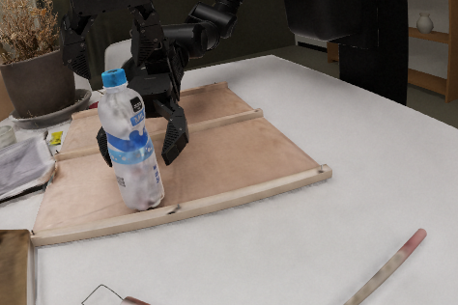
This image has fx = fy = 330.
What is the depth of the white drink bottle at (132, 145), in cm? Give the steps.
Actual size ≈ 5.9 cm
Edge pixels: (109, 152), (151, 141)
Size in pixels = √((151 − 109)² + (152 − 141)²) = 43 px
Distance from the camera = focal length × actual size / size in pixels = 330 × 5.9 / 43 = 45.3 cm
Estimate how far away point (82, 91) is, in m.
1.065
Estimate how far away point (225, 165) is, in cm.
55.8
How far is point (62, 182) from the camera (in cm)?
56.9
